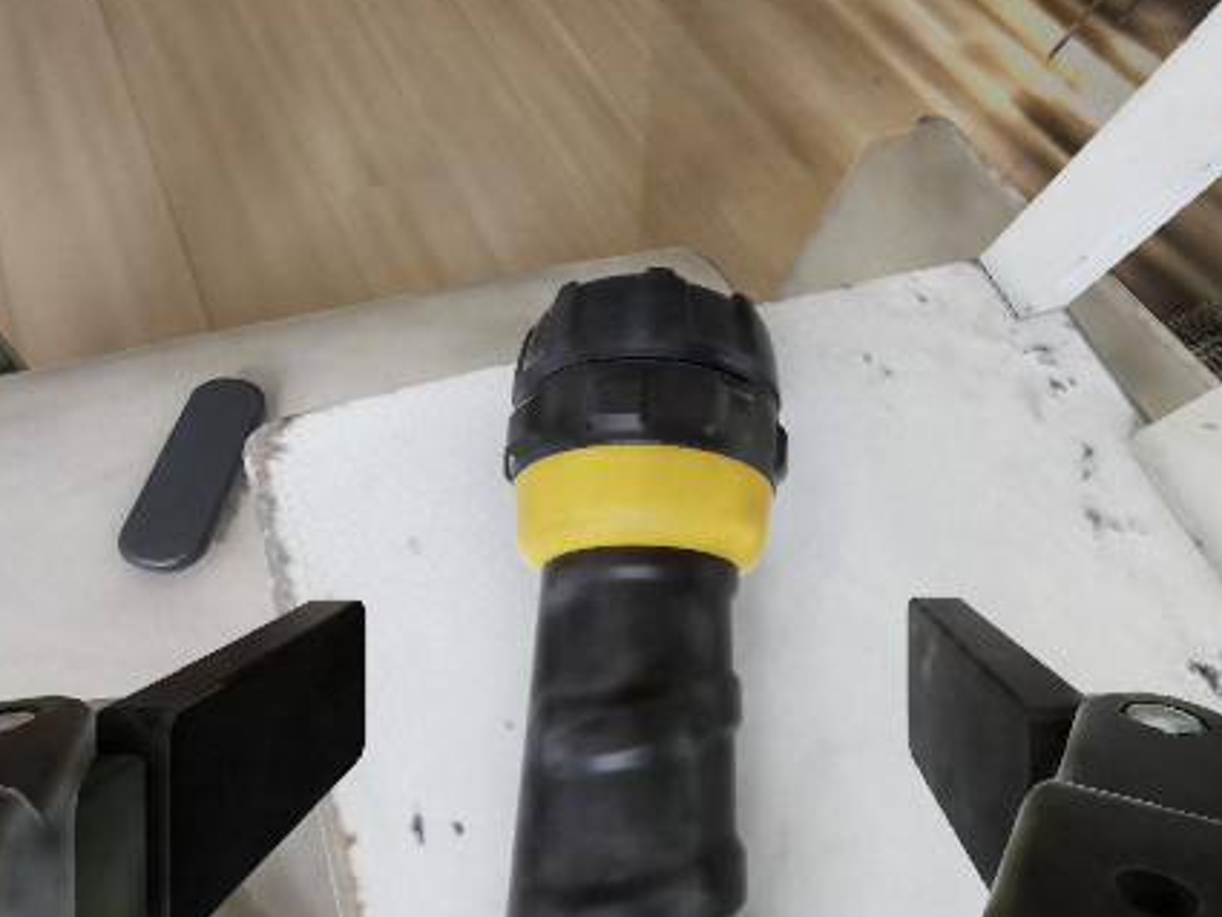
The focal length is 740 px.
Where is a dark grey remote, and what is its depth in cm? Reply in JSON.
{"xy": [185, 461], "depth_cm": 38.9}
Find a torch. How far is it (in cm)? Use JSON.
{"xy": [599, 866], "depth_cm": 12.2}
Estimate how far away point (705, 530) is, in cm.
14.8
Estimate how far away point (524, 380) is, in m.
0.169
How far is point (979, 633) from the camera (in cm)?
8.3
